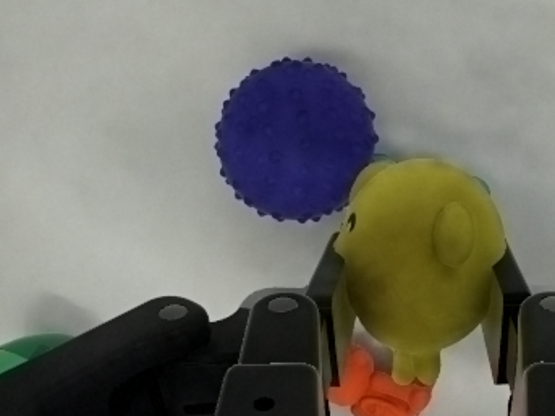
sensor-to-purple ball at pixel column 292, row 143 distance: 20 centimeters.
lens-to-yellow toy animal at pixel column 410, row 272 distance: 9 centimeters.
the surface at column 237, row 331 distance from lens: 8 centimeters.
